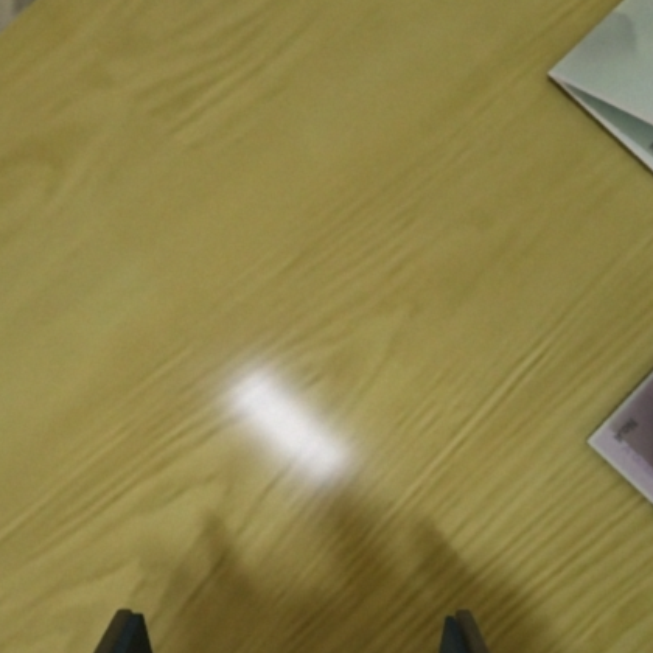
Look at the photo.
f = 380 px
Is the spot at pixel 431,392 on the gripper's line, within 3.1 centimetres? No
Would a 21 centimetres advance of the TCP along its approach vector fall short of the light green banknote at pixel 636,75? No
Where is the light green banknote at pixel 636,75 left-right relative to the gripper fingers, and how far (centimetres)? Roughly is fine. 14 centimetres to the right
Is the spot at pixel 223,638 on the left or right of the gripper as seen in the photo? Left
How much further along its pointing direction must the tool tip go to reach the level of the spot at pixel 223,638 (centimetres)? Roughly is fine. 3 centimetres
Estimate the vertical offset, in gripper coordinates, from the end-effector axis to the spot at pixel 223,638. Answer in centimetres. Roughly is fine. 5 centimetres down
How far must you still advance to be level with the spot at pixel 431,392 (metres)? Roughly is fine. 0.08 metres
